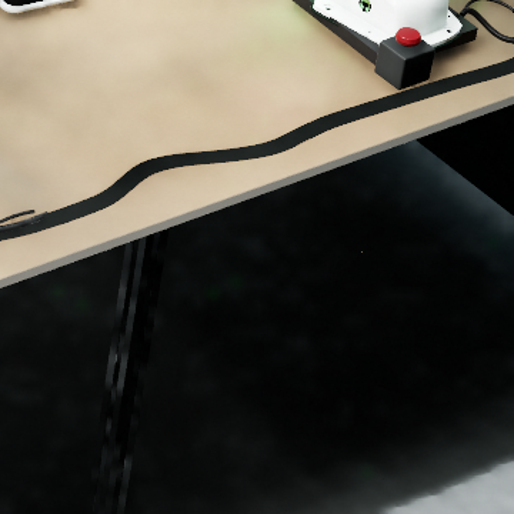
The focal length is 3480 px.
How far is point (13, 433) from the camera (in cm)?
534.5
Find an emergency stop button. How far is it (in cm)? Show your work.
Pixel: (409, 64)
Opposite edges: (398, 89), (411, 27)
Size in pixels = √((411 - 398)² + (89 - 27)²) = 63 px
Actual size ≈ 8.9 cm
Depth = focal length · actual size / size in pixels = 3480 · 8.9 / 63 = 491.6 cm
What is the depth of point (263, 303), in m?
5.683
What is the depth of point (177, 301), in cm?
566.0
